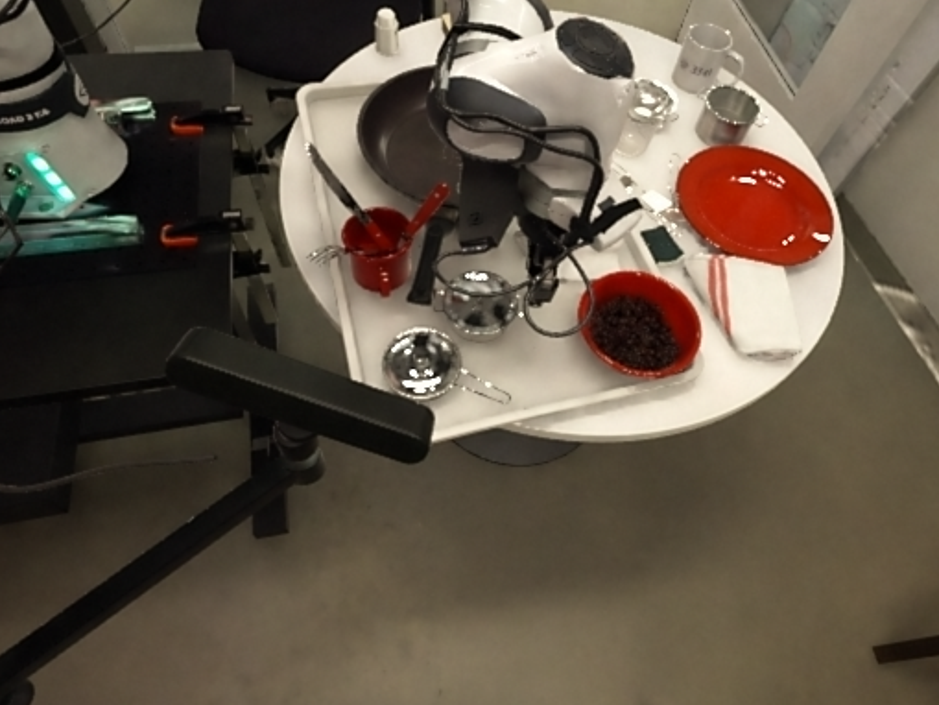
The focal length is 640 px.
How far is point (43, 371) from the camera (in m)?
0.707
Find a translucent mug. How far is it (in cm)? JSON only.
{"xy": [705, 50], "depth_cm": 112.5}
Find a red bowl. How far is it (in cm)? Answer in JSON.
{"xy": [677, 314], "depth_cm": 86.8}
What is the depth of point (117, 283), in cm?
77.8
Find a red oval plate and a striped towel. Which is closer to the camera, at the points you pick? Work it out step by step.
Red oval plate: at (755, 185), depth ≈ 108.0 cm
Striped towel: at (736, 292), depth ≈ 89.9 cm
Depths: 89.9 < 108.0
Closer to the camera: striped towel
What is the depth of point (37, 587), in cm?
127.2
